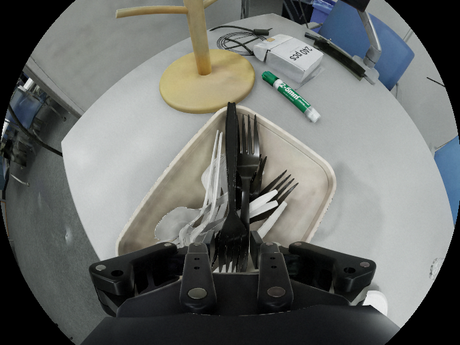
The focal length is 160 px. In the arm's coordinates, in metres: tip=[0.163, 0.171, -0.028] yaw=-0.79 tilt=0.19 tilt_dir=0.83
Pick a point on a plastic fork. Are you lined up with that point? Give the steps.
Plastic fork: at (183, 233)
Going straight down, the gripper lands at: (232, 237)
Error right in the image ≈ -0.050 m
Error up in the image ≈ 0.005 m
Image right, in the arm's axes = (cos(yaw), sin(yaw)) = (cos(-0.79), sin(-0.79)) = (0.704, -0.710)
Image up, in the arm's axes = (-sin(yaw), cos(yaw)) = (0.710, 0.704)
Move = error right × image right + error up × image up = -0.050 × (0.704, -0.710) + 0.005 × (0.710, 0.704) = (-0.032, 0.039) m
New position = tip + move = (0.163, 0.171) + (-0.032, 0.039) = (0.131, 0.210) m
Length of the move = √((-0.032)² + 0.039²) = 0.050 m
Lined up (within 0.02 m)? 0.050 ≥ 0.02, so no
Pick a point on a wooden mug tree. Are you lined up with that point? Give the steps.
Wooden mug tree: at (188, 88)
Going straight down, the gripper lands at: (232, 237)
Error right in the image ≈ -0.067 m
Error up in the image ≈ 0.208 m
Image right, in the arm's axes = (cos(yaw), sin(yaw)) = (cos(-0.79), sin(-0.79)) = (0.704, -0.710)
Image up, in the arm's axes = (-sin(yaw), cos(yaw)) = (0.710, 0.704)
Move = error right × image right + error up × image up = -0.067 × (0.704, -0.710) + 0.208 × (0.710, 0.704) = (0.101, 0.194) m
New position = tip + move = (0.163, 0.171) + (0.101, 0.194) = (0.264, 0.365) m
Length of the move = √(0.101² + 0.194²) = 0.219 m
Lined up (within 0.02 m)? 0.219 ≥ 0.02, so no
